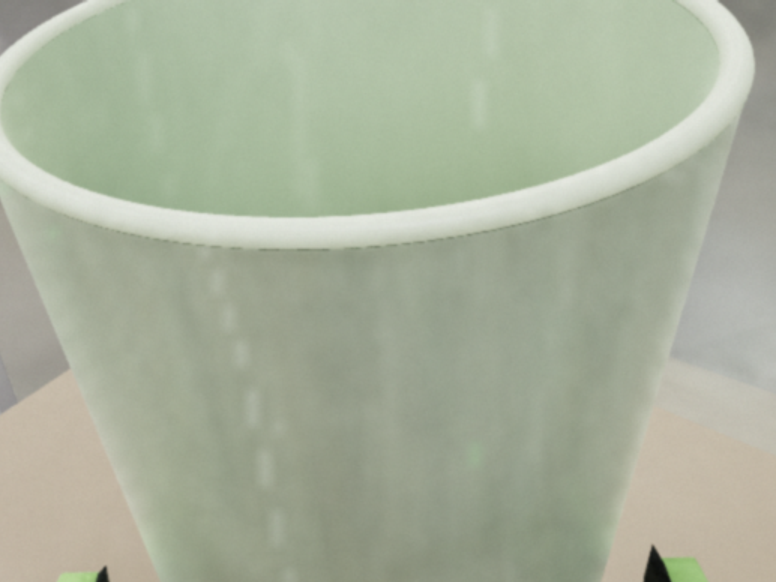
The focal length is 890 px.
Operator: Left/right offset of the spot at pixel <354, 95> with respect to the end effector?
Robot: left 5 mm
Operator: Left or right: which way must the jaws travel to line up with the spot at pixel <239, 186>?
Robot: left
Operator: From the tips of the fingers, how far forward along the approach axis is the spot at pixel <354, 95>?
Robot: 20 mm
Operator: Compute the up-down displacement of the spot at pixel <354, 95> from the gripper's pointing axis in the end effector's frame.
Robot: up 80 mm
Operator: The spot at pixel <239, 186> — depth?
Robot: 154 mm
